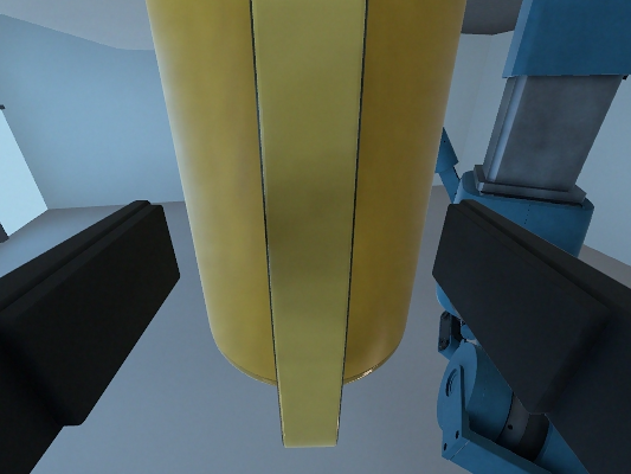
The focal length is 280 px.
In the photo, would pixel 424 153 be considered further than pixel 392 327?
No

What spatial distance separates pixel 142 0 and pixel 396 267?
53.1 centimetres

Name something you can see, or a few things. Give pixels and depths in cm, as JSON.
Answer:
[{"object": "yellow jug", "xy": [287, 282], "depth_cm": 6.6}]

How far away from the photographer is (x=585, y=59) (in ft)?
1.243

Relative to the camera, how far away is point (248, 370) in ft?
0.528

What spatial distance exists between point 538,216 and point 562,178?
0.075 metres

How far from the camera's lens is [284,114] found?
5.2cm

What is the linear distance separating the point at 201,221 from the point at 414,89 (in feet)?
0.341

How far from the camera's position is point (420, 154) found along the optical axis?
117 mm

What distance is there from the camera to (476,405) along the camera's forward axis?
0.252m

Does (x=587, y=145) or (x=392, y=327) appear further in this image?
(x=587, y=145)

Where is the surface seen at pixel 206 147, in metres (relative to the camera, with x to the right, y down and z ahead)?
(-0.042, -0.034, 0.108)

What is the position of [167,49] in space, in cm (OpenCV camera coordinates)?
(-5.4, -6.8, 10.2)

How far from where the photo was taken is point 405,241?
13.5 cm

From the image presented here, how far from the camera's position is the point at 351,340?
0.145 metres

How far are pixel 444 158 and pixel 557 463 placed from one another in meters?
0.805

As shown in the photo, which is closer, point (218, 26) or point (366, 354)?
point (218, 26)

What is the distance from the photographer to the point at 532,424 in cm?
24.0
